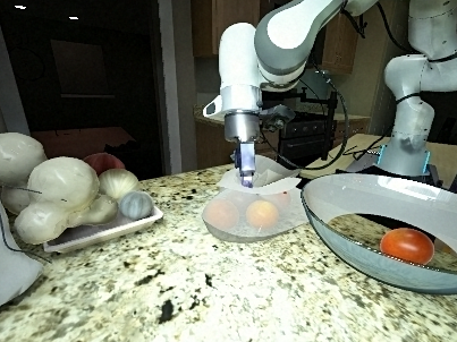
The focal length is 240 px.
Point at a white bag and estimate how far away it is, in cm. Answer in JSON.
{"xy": [273, 214], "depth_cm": 43.5}
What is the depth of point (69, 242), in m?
0.356
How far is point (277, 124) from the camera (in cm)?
49.1
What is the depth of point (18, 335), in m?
0.253
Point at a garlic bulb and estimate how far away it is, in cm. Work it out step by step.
Pixel: (138, 205)
Edge pixels: (125, 194), (147, 215)
Size in pixels = √((147 − 125)² + (215 − 194)²) = 30 px
Actual size ≈ 5.3 cm
Distance from the camera = focal length × actual size ÷ size in pixels = 240 × 5.3 ÷ 30 = 42.4 cm
